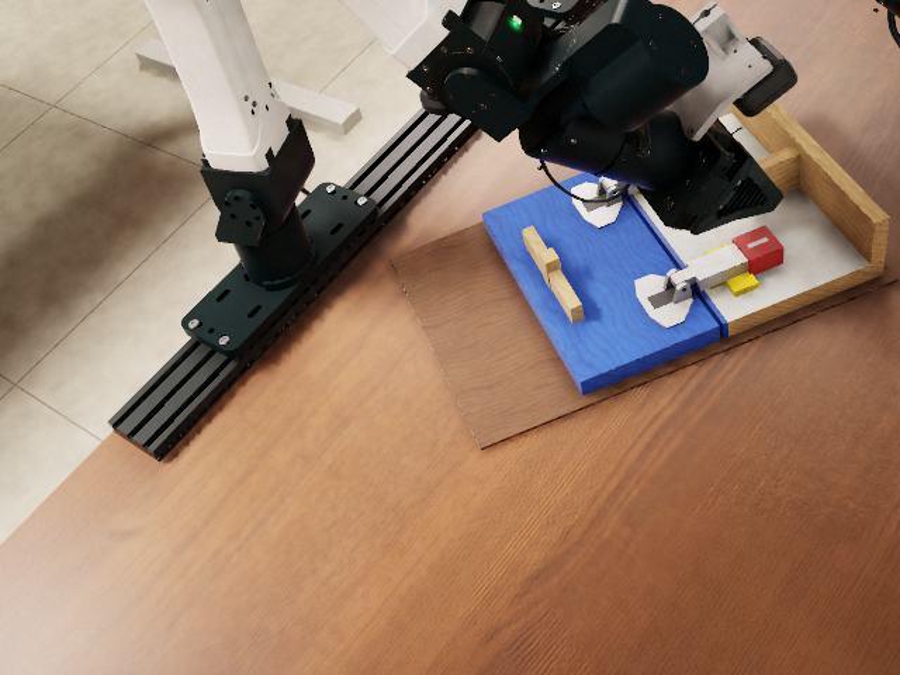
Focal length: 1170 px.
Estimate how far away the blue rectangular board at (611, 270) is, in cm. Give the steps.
True size ≈ 11.7 cm
Edges: (535, 314), (658, 243)
Apparent size = √((658 - 535)² + (314 - 243)²) = 142 px
Distance from the camera = focal length × true size / apparent size = 1170 × 11.7 / 142 = 96.4 cm
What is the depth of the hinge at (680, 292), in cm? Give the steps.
True size ≈ 8.3 cm
Edges: (643, 307), (748, 266)
Apparent size = √((748 - 643)² + (307 - 266)²) = 113 px
Distance from the camera = focal length × true size / apparent size = 1170 × 8.3 / 113 = 85.9 cm
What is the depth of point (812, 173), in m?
0.918
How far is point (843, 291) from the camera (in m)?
0.896
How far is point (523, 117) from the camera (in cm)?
74.8
